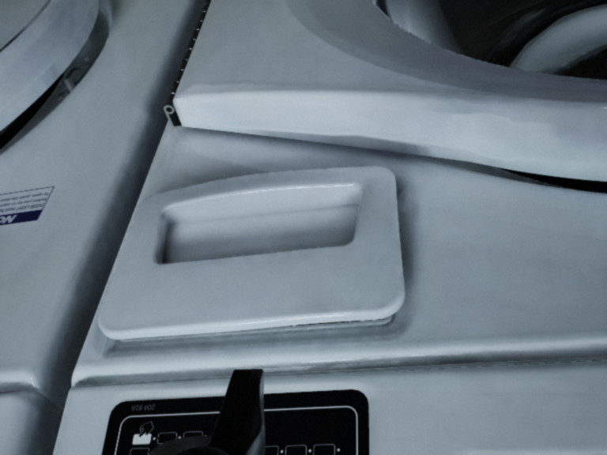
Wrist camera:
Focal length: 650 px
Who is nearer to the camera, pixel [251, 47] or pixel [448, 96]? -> Pixel [448, 96] is closer to the camera.
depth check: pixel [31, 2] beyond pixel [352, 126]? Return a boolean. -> True
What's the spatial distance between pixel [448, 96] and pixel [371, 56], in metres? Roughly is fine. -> That's roughly 0.06 m.
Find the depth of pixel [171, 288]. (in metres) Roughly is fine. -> I'd say 0.29 m.
